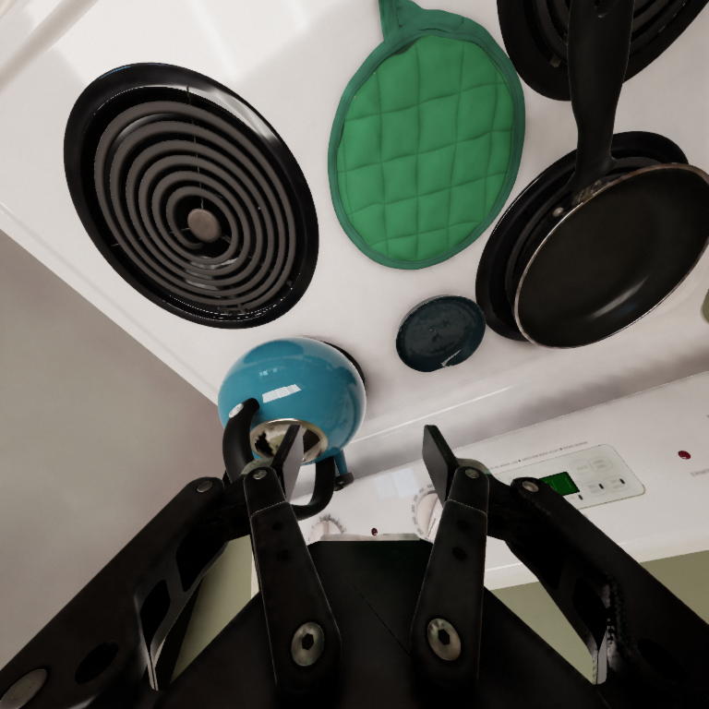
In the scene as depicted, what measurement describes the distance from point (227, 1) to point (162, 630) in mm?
362

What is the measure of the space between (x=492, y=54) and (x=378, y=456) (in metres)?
0.508

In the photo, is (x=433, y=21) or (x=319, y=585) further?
(x=433, y=21)

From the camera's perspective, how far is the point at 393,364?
400mm

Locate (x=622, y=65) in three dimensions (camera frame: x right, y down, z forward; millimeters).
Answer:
(170, -183, 156)

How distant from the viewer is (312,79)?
0.691ft

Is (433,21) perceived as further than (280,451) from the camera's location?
Yes

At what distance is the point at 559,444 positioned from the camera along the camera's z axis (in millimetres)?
302

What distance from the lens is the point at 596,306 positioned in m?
0.345

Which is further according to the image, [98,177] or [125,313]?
[125,313]

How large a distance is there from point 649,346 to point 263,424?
1.899ft

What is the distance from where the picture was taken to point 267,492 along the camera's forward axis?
0.086 m

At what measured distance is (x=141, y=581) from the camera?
61 mm

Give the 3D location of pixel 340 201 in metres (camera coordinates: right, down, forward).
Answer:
(-0.015, -0.161, 0.260)

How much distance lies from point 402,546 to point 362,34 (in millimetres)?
337

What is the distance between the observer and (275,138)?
0.228 metres

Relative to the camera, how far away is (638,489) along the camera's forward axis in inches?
10.24
